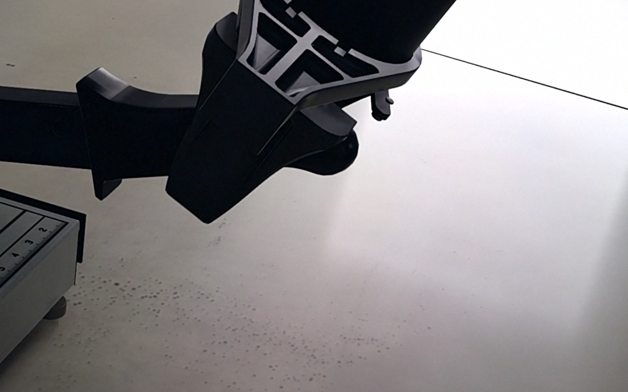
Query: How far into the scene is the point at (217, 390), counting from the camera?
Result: I'd estimate 39.2 centimetres.
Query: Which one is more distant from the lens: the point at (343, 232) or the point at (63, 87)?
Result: The point at (63, 87) sits farther back.
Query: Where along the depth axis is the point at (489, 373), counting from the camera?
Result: Estimated at 43.1 centimetres.
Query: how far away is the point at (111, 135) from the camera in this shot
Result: I'd estimate 39.0 centimetres.
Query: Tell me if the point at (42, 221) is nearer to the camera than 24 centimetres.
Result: no
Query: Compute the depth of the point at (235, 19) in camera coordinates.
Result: 35.2 centimetres from the camera.
